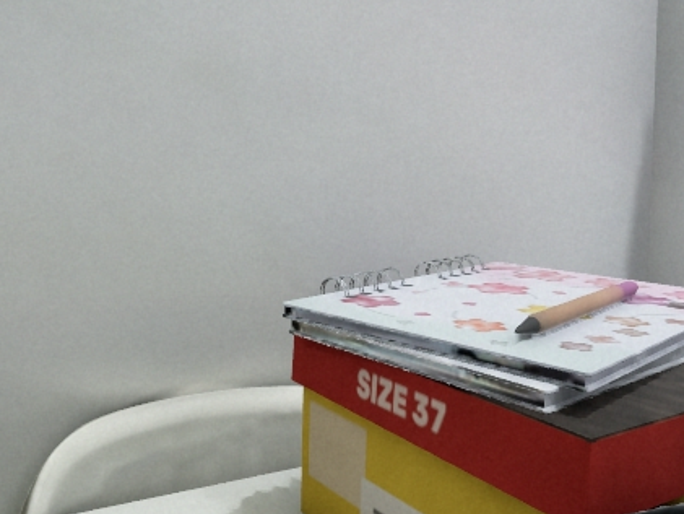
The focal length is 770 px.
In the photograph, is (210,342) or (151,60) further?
(210,342)

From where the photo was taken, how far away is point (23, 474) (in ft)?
1.570

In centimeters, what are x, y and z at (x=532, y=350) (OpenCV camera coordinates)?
(7.5, 3.7, 31.9)

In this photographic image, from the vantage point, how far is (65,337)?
481 mm

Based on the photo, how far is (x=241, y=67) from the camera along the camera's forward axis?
0.517 m

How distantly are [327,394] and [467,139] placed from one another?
298 mm

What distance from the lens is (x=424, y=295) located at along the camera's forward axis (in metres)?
0.424

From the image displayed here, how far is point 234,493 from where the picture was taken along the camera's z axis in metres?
0.454

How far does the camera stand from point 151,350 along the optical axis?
0.511 meters

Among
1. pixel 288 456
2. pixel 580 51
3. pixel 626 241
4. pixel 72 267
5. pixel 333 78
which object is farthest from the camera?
pixel 626 241

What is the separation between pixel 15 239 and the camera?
457mm

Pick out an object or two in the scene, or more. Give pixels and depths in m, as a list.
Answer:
- pencil (535, 327): 0.337 m
- white notepad (496, 381): 0.312 m
- spiral notebook (475, 309): 0.391 m

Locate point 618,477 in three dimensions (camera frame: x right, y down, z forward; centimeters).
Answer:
(9.6, 7.6, 28.3)

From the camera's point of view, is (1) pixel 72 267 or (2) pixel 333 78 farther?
(2) pixel 333 78

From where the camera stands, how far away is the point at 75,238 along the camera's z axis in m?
0.475

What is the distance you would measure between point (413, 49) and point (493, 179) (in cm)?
12.8

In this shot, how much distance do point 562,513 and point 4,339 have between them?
33.6 centimetres

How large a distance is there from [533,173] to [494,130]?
0.181ft
